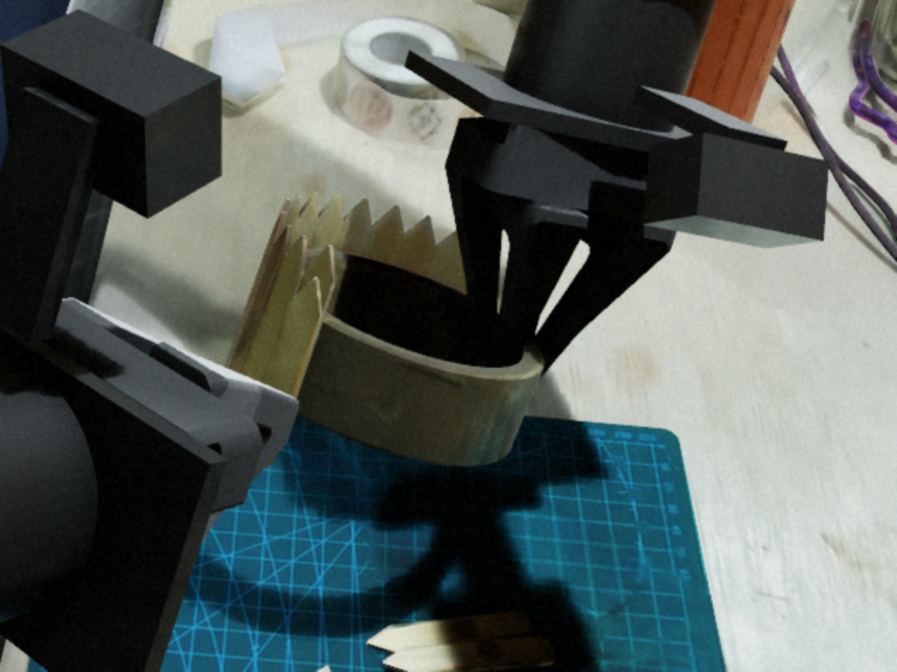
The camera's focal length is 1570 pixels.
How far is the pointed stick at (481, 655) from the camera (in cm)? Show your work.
Physical size ≈ 5.9 cm
Edge pixels: (381, 663), (555, 650)
Size in pixels = √((555 − 381)² + (663 − 650)²) = 174 px
Distance = focal length × physical size / size in pixels = 1570 × 5.9 / 174 = 53.2 cm
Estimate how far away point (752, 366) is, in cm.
64.6
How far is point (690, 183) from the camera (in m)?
0.410
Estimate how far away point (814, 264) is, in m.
0.705
